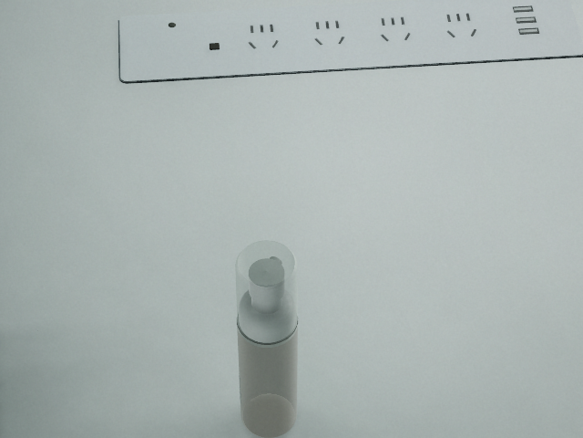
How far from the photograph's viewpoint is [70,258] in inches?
33.56

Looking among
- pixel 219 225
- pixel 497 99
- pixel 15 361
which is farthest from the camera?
pixel 497 99

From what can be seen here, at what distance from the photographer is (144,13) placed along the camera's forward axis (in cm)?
98.4

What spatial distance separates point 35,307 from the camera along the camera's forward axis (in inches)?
32.68

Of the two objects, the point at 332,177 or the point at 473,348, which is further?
the point at 332,177

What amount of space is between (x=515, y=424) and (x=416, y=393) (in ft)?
0.175

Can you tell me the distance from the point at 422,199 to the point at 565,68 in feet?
0.475

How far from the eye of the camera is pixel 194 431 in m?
0.779

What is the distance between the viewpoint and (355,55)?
3.141 ft

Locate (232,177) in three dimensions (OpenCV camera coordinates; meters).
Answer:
(-0.035, -0.024, 0.892)

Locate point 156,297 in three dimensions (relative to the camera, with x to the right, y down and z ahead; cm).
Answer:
(-7.5, 4.3, 83.5)

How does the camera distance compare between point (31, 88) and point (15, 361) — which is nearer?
point (15, 361)

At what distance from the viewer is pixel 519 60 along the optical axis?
0.956 meters

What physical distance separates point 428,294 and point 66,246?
20.6 centimetres

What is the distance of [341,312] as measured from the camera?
828mm

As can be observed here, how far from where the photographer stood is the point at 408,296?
0.836m

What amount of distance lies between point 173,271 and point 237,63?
168 millimetres
